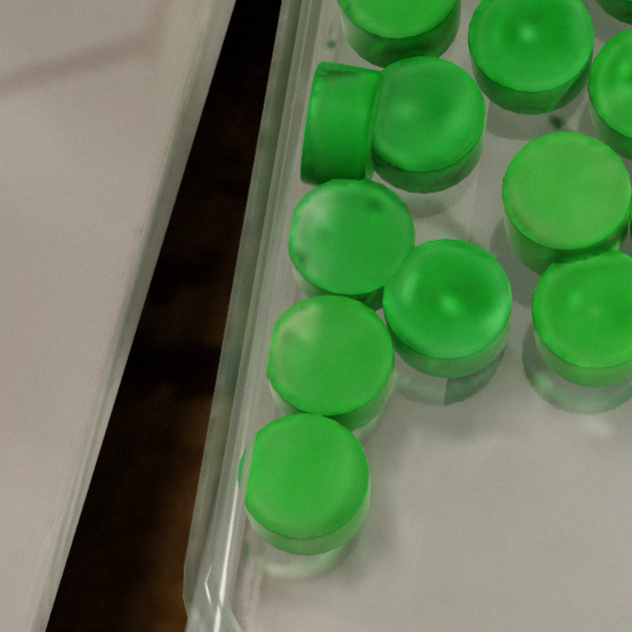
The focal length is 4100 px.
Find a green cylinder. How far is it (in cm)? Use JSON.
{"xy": [561, 175], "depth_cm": 59.9}
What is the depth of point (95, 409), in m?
0.584
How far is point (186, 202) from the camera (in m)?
0.974
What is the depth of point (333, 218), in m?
0.601
